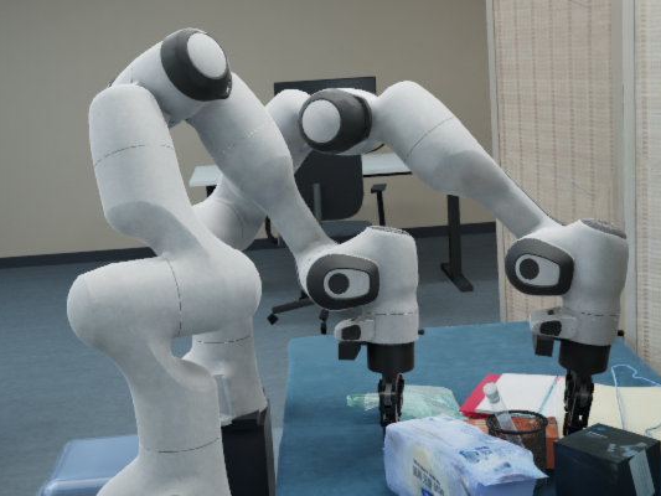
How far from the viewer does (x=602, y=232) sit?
149.2 centimetres

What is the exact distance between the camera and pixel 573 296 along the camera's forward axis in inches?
60.02

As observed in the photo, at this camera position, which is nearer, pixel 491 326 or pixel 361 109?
pixel 361 109

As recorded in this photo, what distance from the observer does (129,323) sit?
4.176 feet

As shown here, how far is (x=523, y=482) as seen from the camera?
1376mm

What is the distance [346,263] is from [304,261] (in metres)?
0.118

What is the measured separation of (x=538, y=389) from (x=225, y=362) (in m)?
0.575

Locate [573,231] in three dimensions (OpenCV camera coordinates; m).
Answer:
(0.361, -0.025, 1.519)

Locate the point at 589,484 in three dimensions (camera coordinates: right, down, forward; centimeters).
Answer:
(35.6, 32.5, 140.7)

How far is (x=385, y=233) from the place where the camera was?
1565 millimetres

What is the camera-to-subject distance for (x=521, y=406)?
5.909 ft

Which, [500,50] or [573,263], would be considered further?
[500,50]

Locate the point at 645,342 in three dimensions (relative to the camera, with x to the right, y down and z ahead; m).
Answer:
(0.691, 0.208, 2.246)

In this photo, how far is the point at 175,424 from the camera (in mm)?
1322

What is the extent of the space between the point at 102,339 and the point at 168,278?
0.111 metres

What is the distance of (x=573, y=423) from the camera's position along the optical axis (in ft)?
5.035

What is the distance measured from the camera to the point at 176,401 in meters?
1.317

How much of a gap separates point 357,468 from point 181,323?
18.10 inches

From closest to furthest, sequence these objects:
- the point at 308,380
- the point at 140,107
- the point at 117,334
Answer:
the point at 117,334 < the point at 140,107 < the point at 308,380

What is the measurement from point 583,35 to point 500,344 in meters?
0.705

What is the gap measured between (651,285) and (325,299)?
959 millimetres

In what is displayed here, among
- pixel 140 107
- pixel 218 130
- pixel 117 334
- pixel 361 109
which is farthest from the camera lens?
pixel 361 109
